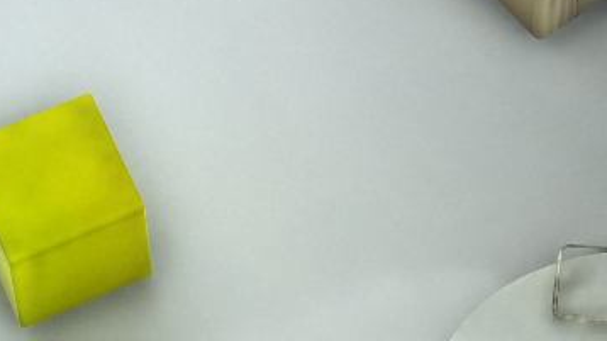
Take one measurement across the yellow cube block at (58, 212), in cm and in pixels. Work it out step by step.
Actual span ≈ 4.0 cm
Edges: (20, 120), (94, 298)
Span in the image = √((94 − 20)² + (298 − 120)²) = 193 px
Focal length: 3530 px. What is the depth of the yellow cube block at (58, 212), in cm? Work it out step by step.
Depth = focal length × actual span / span in the image = 3530 × 4.0 / 193 = 73.2 cm
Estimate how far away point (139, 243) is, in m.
0.711
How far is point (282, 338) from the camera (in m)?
0.717
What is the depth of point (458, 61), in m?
0.750
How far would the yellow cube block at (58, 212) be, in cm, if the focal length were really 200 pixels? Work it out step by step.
Depth = focal length × actual span / span in the image = 200 × 4.0 / 193 = 4.1 cm
